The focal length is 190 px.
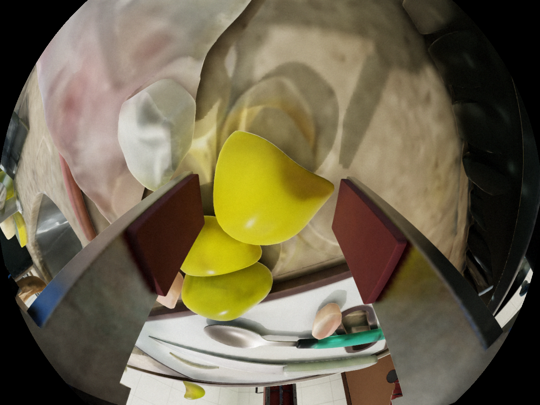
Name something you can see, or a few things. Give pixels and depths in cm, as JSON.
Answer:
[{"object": "kitchen knife", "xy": [245, 366], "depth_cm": 16.6}, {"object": "yellow fruit", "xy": [248, 185], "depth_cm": 5.6}, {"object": "metal spoon", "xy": [219, 333], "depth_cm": 13.5}]

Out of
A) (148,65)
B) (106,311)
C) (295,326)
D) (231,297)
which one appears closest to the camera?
(106,311)

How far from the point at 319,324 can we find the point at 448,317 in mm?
117

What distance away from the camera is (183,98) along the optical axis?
2.22 inches

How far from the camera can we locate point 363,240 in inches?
1.93

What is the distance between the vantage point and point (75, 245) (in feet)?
1.02

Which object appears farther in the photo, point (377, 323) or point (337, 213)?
point (377, 323)

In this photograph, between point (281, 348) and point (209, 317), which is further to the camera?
point (281, 348)

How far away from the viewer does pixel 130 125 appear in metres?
0.05

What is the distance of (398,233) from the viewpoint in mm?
35

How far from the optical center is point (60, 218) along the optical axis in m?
0.22

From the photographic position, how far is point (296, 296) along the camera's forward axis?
0.387 ft

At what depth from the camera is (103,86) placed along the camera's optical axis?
0.136 feet

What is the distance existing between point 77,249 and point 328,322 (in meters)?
0.62

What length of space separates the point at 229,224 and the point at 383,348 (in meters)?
0.28

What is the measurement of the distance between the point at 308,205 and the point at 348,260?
0.078 feet

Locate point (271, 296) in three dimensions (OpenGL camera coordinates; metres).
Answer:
(0.001, -0.064, -0.117)

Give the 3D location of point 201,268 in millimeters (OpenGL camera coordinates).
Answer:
(-35, -34, -88)
